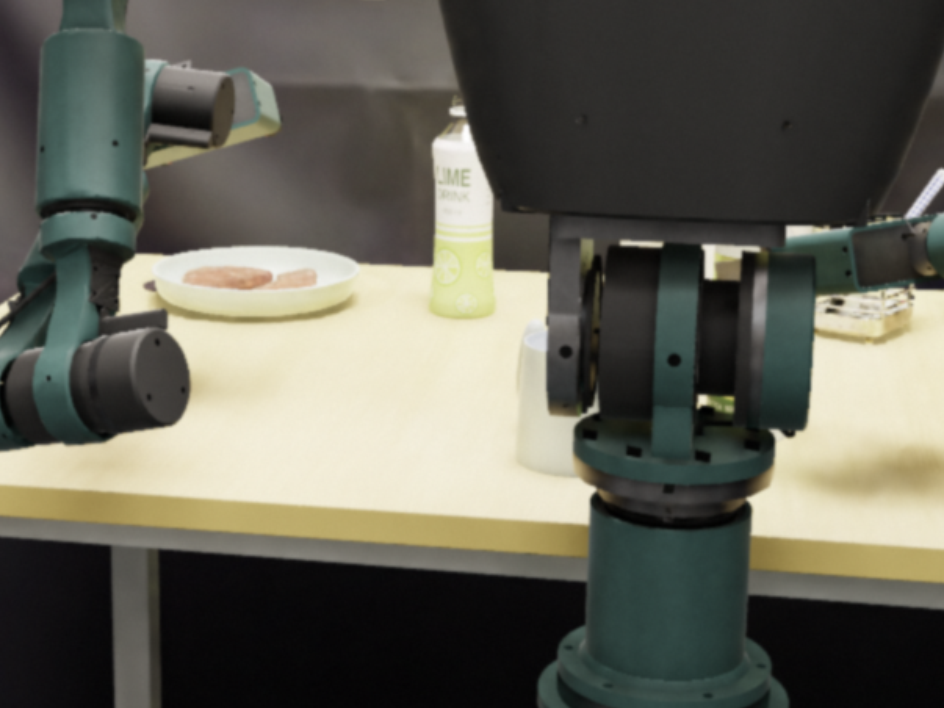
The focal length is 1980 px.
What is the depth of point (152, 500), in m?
1.411
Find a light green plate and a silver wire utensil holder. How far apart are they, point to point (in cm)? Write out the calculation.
Light green plate: at (340, 282), depth ≈ 192.4 cm
Silver wire utensil holder: at (872, 312), depth ≈ 181.9 cm
Difference across the image ≈ 49.1 cm
Depth difference = 192.4 − 181.9 = 10.5 cm
Distance = √(difference across the image² + depth difference²) = √(49.1² + 10.5²) = 50.2 cm
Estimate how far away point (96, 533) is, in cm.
149.2
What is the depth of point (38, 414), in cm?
118.1
